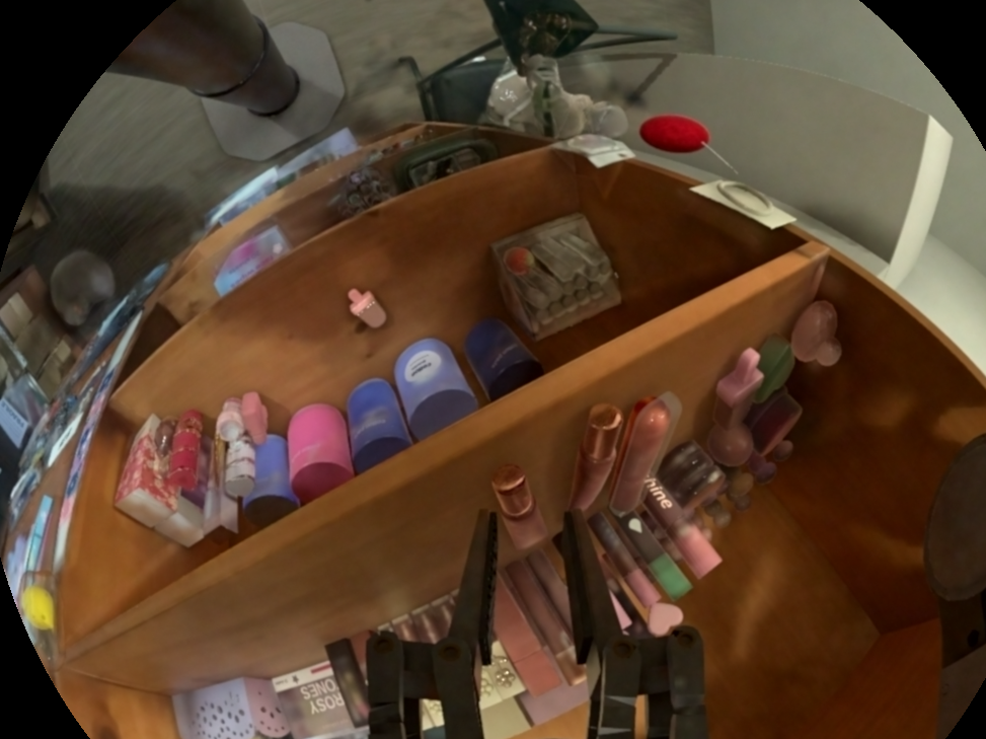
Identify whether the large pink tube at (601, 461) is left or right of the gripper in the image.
right
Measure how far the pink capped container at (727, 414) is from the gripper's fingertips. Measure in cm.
18
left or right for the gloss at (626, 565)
right
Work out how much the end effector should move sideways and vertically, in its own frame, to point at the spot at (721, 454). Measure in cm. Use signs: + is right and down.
[16, 3]
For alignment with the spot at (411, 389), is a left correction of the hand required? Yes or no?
Yes.
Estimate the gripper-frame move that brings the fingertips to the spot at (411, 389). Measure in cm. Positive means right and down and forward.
[-14, 5, 32]
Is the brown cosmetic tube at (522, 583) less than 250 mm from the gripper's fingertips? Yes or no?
Yes.
